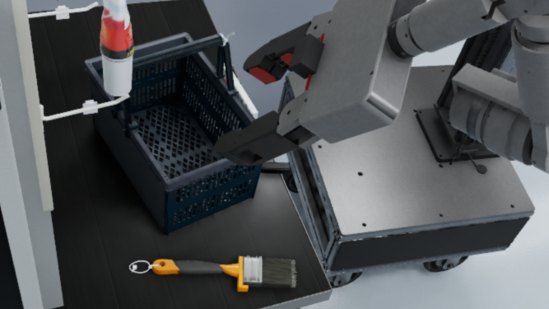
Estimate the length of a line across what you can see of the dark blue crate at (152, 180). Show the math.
True span ≈ 32.6 cm
Edge pixels: (154, 40), (197, 220)
Span in the image = √((197 - 154)² + (220 - 40)²) = 185 px
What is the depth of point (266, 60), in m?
0.951
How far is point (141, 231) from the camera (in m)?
1.212
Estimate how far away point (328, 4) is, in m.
2.793
